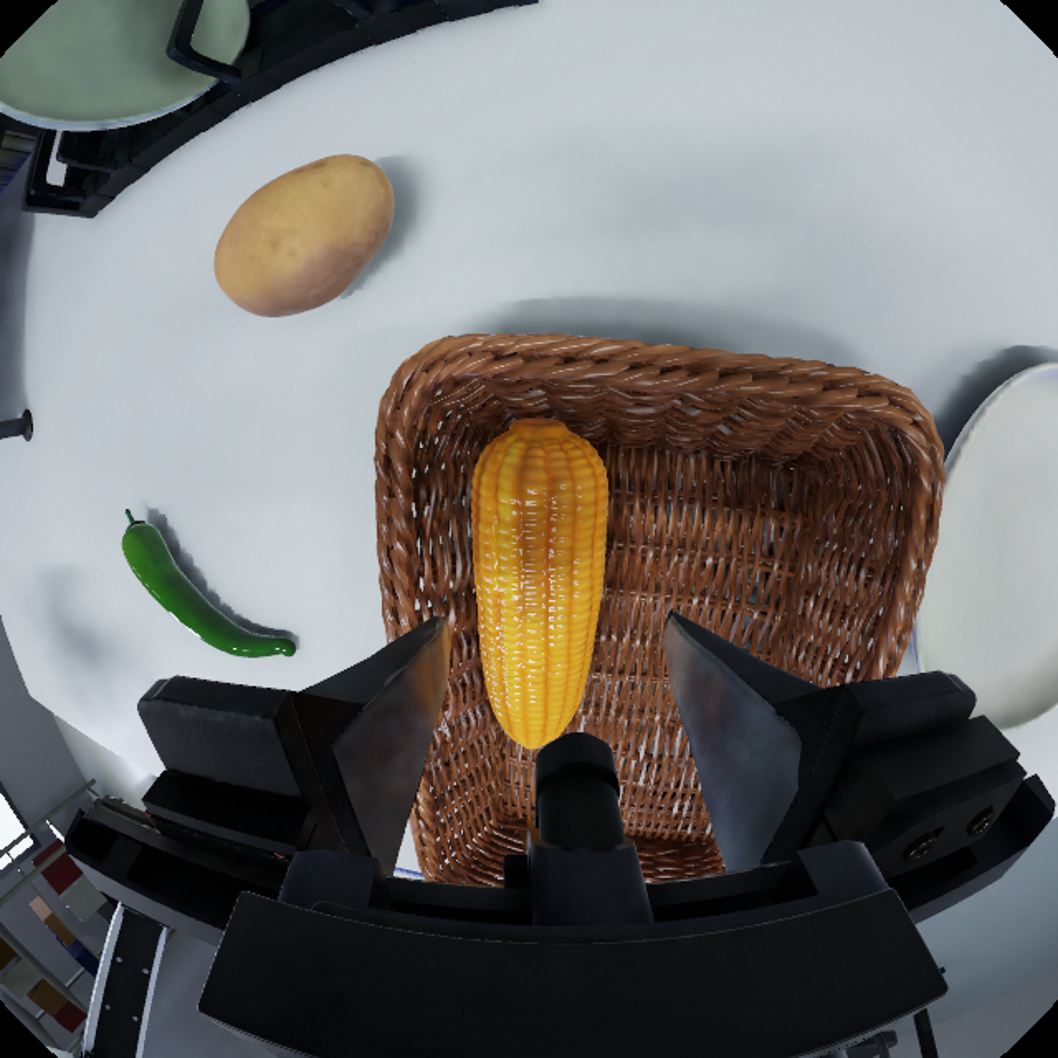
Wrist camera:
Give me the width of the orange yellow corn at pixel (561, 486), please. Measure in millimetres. Approximately 45 mm
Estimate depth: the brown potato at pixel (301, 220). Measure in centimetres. Approximately 14.7 cm
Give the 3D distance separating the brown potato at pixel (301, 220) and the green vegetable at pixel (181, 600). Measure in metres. Approximately 0.243 m
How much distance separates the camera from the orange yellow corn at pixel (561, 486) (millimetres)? Approximately 149 mm
